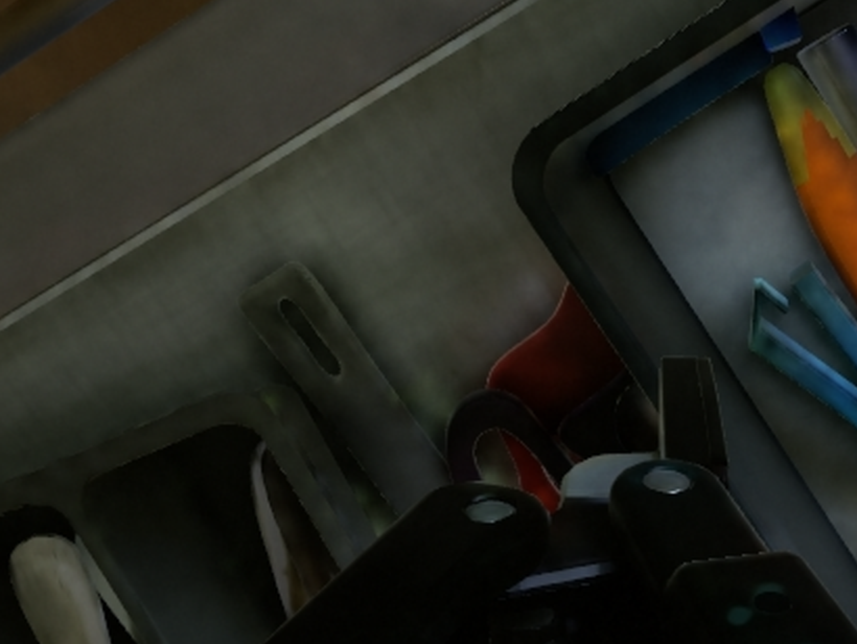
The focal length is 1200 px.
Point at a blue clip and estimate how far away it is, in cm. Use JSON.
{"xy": [603, 155], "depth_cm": 29.2}
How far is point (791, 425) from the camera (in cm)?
32.8
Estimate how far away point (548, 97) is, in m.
0.32
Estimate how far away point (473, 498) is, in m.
0.12
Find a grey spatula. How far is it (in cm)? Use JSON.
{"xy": [406, 461], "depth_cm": 33.9}
